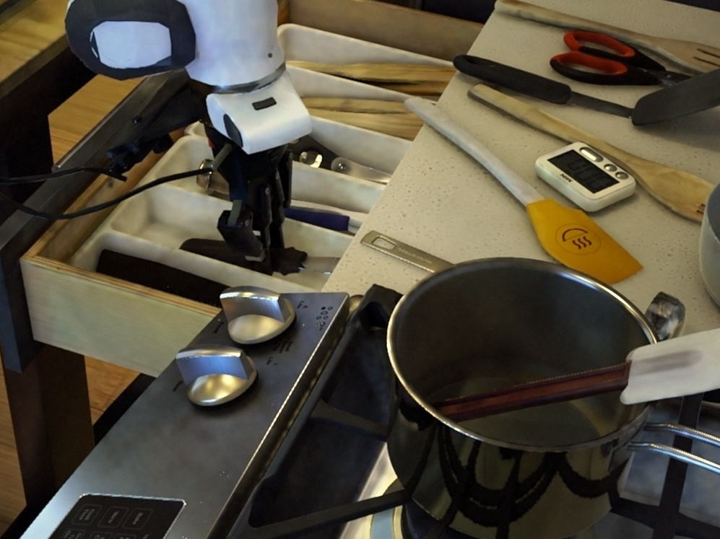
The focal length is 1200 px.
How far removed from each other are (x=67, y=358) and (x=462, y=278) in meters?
0.922

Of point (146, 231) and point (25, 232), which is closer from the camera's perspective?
point (25, 232)

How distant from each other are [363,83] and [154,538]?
84.8 cm

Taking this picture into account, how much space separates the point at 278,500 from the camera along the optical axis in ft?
2.624

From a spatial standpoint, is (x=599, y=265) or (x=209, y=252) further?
(x=209, y=252)

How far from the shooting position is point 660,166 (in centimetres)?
113.1

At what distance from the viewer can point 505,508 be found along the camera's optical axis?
709 millimetres

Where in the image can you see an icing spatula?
(287,257)

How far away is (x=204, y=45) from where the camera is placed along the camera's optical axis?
3.306ft

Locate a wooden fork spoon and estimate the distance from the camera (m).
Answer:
(671, 180), 1.118 m

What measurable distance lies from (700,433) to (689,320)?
0.997 ft

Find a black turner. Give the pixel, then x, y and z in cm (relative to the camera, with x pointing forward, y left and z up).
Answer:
[677,94], at (119.9, -31.8, 17.5)

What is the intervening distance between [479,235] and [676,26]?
0.477 metres

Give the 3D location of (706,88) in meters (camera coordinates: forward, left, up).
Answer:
(1.178, -0.341, 0.178)

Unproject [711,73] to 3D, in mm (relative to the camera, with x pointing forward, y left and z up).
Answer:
(1197, -351, 196)

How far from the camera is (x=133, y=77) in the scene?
40.54 inches

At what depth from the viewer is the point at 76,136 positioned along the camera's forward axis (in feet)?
8.911

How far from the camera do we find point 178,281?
118.7 cm

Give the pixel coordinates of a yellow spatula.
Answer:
(601, 258)

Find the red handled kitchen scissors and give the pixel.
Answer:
[632,64]

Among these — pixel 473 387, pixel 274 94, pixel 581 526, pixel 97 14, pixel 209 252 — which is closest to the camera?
pixel 581 526

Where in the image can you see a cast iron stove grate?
(379, 306)

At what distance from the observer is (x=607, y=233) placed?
41.89 inches
